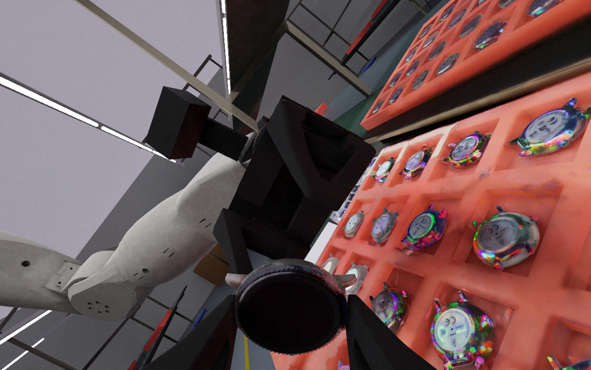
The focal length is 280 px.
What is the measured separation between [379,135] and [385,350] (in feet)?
2.020

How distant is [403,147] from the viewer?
415mm

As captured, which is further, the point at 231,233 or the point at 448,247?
the point at 448,247

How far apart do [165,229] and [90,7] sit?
46.24 inches

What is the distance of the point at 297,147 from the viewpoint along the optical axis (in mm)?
135

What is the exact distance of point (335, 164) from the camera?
0.167m

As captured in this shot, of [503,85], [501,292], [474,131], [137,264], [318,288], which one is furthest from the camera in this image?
[137,264]

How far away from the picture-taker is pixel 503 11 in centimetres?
40.3

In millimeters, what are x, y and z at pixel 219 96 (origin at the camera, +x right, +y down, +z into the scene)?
(-313, -361, 1145)

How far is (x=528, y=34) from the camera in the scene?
1.088ft

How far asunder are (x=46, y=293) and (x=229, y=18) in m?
0.670

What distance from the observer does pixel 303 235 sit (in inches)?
7.92

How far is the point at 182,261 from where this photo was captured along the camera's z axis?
0.382 metres

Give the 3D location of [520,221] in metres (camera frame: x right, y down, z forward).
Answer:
(0.152, 0.025, 0.189)

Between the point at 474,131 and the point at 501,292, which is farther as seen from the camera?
the point at 474,131

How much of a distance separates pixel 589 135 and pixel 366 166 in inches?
6.21

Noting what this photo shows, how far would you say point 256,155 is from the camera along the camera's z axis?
180 millimetres
